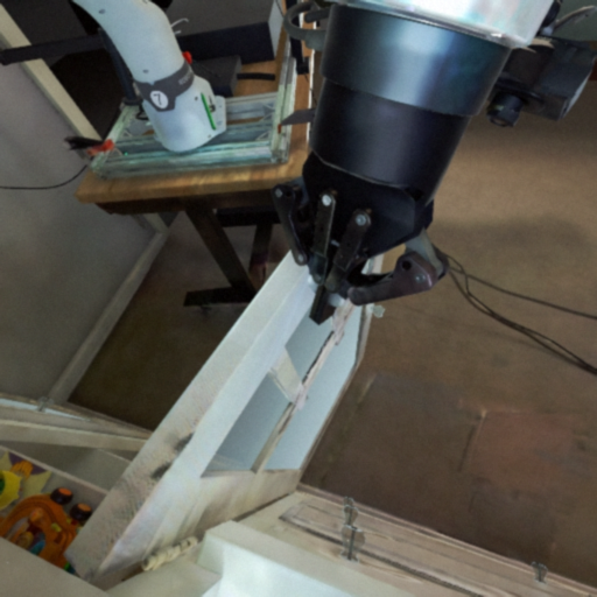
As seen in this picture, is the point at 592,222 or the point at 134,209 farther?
the point at 592,222

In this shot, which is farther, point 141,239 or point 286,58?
point 141,239

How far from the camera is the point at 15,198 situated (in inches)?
38.27

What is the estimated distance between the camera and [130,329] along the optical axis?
4.527 feet

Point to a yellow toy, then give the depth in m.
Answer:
(9,491), 0.433 m

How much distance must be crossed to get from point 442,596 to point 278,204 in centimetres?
46.6

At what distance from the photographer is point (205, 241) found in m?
0.911

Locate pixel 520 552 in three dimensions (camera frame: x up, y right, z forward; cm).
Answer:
(-72.3, 63.3, 84.6)

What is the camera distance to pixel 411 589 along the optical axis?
0.330 meters

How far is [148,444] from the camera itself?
20.0cm

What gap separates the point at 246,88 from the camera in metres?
0.902

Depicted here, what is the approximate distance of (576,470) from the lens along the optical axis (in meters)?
0.923

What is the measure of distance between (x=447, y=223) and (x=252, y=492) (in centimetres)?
149.0

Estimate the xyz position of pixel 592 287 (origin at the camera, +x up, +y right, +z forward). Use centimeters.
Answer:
(4.5, 120.9, 121.9)

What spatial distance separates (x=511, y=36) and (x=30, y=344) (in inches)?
58.06

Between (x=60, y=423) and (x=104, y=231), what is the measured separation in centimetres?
89.2

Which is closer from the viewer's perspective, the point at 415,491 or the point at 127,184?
the point at 127,184

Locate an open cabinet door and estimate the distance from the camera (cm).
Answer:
(281,397), 39.3 cm

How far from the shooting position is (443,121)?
11.9cm
